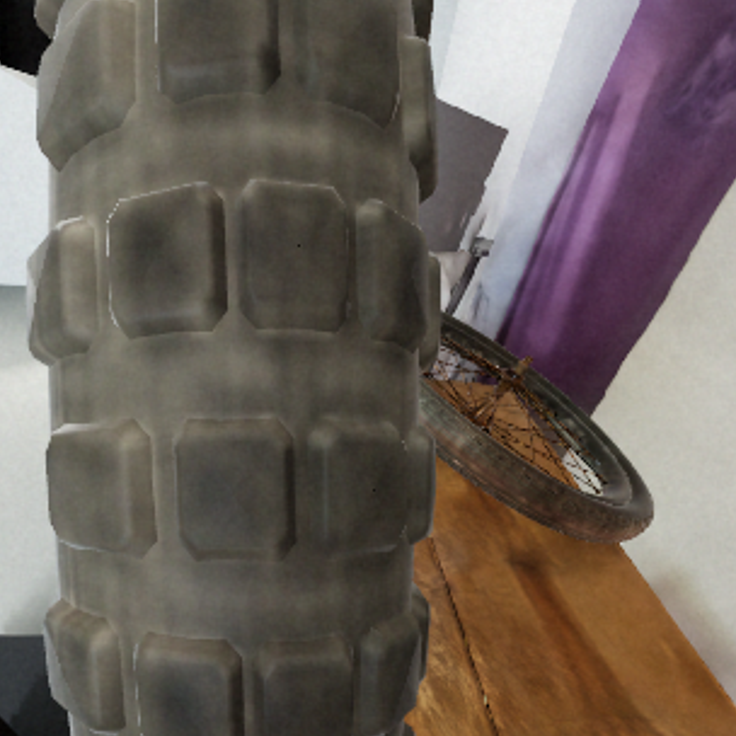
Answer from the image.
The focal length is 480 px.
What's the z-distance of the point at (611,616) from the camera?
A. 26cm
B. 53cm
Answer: B.
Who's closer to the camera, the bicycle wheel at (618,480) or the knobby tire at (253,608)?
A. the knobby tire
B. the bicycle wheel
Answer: A.
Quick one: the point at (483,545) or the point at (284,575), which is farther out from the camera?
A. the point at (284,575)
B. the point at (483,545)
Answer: B.
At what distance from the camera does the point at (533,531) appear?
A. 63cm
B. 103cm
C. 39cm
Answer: A.
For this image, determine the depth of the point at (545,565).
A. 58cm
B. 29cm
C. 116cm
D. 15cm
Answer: A.
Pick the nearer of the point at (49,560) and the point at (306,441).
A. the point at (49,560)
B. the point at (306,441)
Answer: B.
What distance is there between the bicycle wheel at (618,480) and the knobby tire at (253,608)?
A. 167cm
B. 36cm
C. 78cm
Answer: C.
